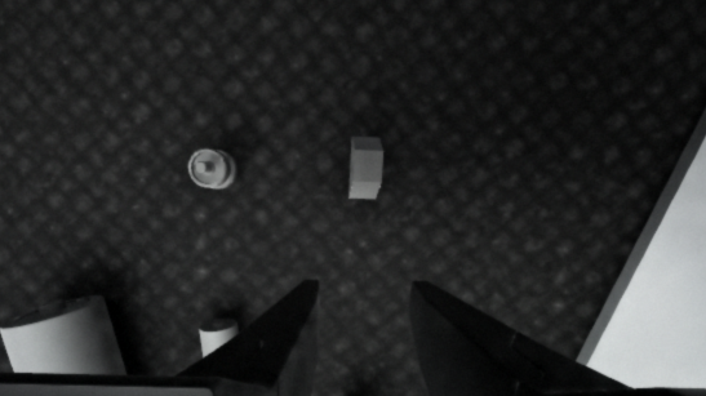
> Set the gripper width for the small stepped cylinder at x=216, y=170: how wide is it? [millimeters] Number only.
13
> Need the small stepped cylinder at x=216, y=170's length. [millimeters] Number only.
18
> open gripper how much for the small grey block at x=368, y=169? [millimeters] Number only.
11
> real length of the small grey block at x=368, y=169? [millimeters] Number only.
21
